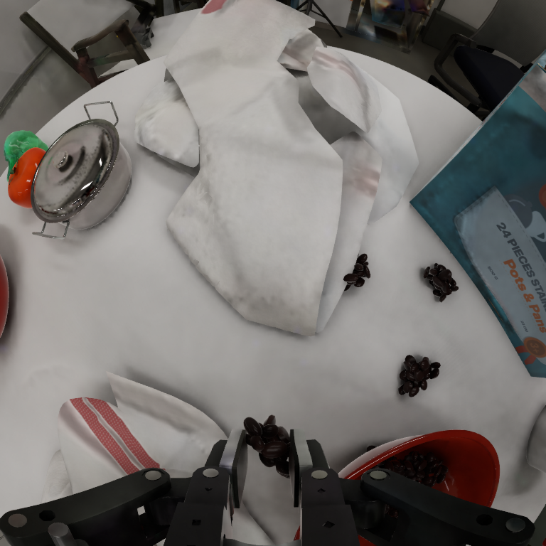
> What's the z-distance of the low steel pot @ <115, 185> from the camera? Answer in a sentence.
The low steel pot @ <115, 185> is at a depth of 18.3 cm.
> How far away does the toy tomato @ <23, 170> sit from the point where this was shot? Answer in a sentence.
In this image, the depth of the toy tomato @ <23, 170> is roughly 16.8 cm.
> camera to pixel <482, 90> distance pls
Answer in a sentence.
Measured from the camera, pixel <482, 90> is 59.3 cm away.
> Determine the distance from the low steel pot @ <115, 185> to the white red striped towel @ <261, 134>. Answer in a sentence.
Between the low steel pot @ <115, 185> and the white red striped towel @ <261, 134>, the distance is 12.2 cm.
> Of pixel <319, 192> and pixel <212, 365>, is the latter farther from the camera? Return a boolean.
true
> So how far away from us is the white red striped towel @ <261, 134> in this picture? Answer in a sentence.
The camera sees the white red striped towel @ <261, 134> at a depth of 15.6 cm.
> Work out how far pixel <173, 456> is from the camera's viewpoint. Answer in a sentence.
The depth of pixel <173, 456> is 15.3 cm.
